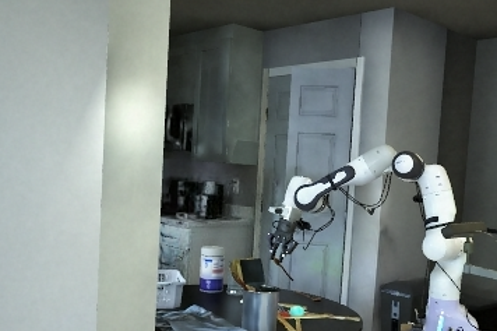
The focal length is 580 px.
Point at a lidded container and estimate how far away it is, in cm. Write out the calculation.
Location: (211, 285)
Edge pixels: (210, 293), (212, 255)
Size in pixels = sqrt((212 - 210)^2 + (293 - 255)^2) = 38 px
True size: about 17.6 cm
Depth = focal length * true size / size in pixels = 580 * 17.6 / 38 = 268.6 cm
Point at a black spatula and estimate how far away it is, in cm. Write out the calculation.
Location: (254, 275)
Edge pixels: (250, 259), (255, 287)
Size in pixels = sqrt((255 - 250)^2 + (287 - 259)^2) = 28 px
True size: about 10.0 cm
Depth = focal length * true size / size in pixels = 580 * 10.0 / 28 = 207.1 cm
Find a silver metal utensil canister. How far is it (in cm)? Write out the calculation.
Location: (261, 303)
Edge pixels: (242, 310), (277, 310)
Size in pixels = 277 - 242 = 35 px
True size: about 12.7 cm
Depth = focal length * true size / size in pixels = 580 * 12.7 / 35 = 210.5 cm
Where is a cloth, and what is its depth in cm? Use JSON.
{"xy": [172, 323], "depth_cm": 207.5}
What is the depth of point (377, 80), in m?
3.858
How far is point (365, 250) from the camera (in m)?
3.943
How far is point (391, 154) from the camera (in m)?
2.183
